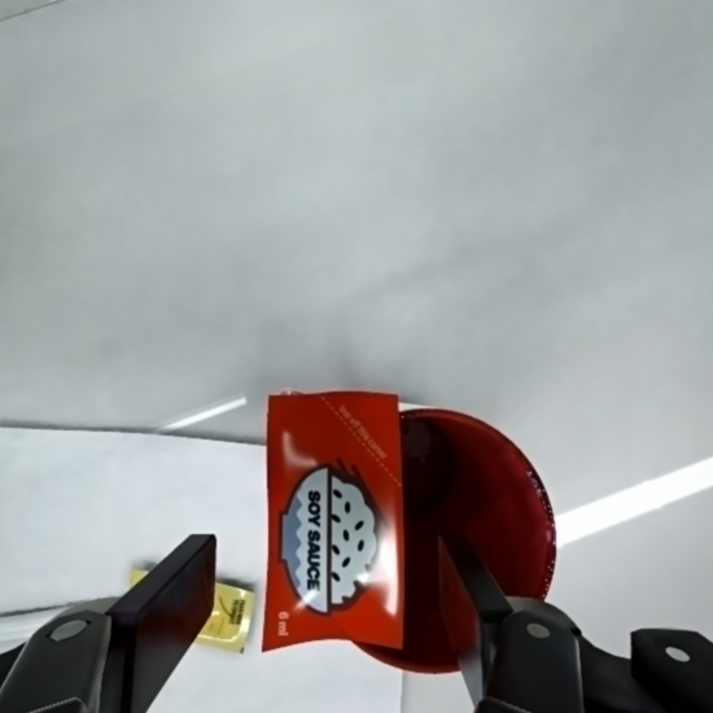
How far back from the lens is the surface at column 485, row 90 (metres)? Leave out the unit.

0.245

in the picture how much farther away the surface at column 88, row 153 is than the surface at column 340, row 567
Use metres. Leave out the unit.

0.123

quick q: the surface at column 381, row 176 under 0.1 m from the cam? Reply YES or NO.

NO

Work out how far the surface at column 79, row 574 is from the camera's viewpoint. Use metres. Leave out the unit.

0.244

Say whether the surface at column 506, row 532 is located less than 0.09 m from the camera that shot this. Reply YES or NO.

NO

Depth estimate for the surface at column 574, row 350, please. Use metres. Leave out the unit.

0.241

